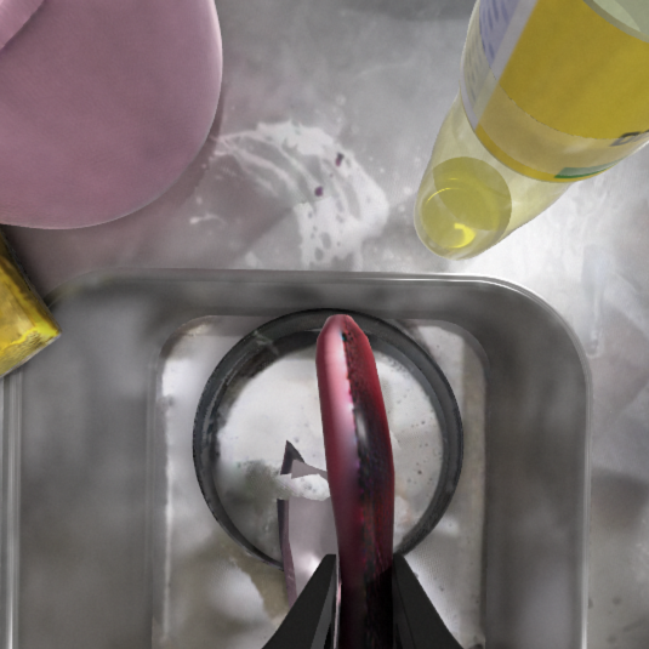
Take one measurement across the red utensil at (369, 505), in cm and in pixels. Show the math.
Physical size ≈ 1.6 cm
Endpoints: (332, 507), (394, 505)
Size in the image = √((394 - 332)² + (507 - 505)²) = 62 px
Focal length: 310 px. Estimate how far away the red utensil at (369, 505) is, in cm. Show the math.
Depth = focal length × physical size / size in the image = 310 × 1.6 / 62 = 8.0 cm
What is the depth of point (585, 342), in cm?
22.6
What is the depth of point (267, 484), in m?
0.346
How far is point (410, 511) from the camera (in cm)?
34.2
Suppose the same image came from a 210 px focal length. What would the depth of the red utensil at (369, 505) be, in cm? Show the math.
Depth = focal length × physical size / size in the image = 210 × 1.6 / 62 = 5.4 cm
